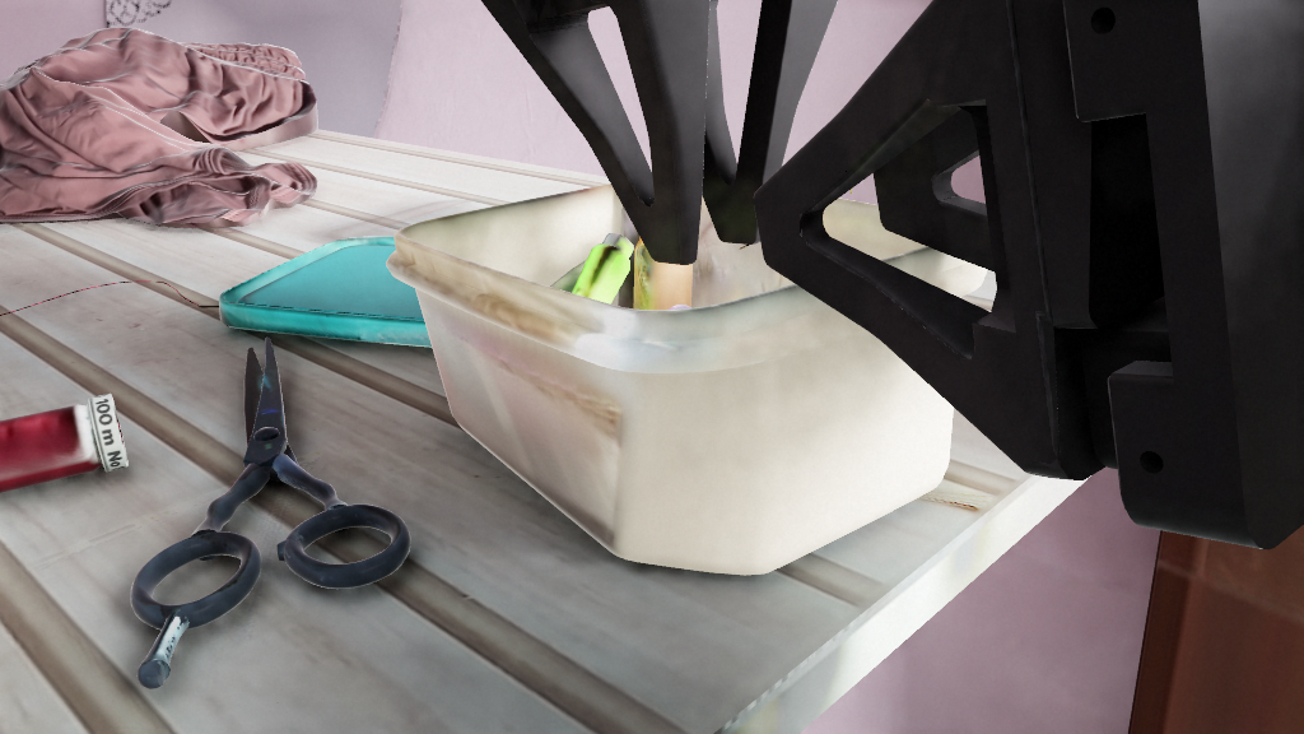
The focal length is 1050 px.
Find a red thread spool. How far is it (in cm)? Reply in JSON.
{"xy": [79, 451], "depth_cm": 25.8}
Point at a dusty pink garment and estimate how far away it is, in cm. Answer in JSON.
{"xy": [177, 142], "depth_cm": 60.1}
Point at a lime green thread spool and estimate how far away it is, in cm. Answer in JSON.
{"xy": [594, 282], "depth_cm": 27.7}
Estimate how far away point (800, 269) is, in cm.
18.8
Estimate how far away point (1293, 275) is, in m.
0.107
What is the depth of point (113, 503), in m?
0.255
